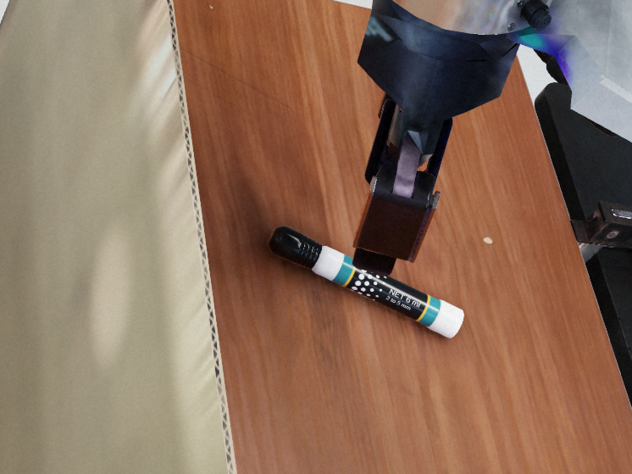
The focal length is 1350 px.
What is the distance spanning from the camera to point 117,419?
0.579 m

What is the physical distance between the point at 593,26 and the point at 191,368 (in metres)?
0.235

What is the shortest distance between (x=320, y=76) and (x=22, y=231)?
22.1 cm

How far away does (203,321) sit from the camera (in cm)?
50.6

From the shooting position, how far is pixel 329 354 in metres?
0.742

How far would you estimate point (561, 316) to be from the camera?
0.842m

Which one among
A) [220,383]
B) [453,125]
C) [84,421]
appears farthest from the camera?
[453,125]

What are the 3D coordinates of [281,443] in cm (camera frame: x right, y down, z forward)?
(-1.7, 10.6, 69.5)

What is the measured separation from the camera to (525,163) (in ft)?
3.000

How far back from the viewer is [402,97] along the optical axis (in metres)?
0.624

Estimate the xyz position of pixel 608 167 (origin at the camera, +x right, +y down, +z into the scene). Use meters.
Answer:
(0.215, -0.051, 0.989)

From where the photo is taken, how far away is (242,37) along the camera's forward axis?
0.860m

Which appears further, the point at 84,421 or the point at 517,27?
the point at 84,421

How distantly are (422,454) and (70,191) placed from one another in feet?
0.764

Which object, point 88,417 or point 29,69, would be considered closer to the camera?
point 88,417

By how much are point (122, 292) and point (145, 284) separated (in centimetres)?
3.0

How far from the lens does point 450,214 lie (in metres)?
0.851

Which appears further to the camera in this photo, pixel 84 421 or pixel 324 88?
pixel 324 88

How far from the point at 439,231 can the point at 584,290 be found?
107mm

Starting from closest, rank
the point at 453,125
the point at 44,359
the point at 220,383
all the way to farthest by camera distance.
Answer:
the point at 220,383
the point at 44,359
the point at 453,125

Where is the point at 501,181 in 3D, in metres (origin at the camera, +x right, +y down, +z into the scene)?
(0.123, -0.037, 0.893)

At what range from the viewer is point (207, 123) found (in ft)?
2.633

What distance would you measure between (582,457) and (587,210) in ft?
0.736
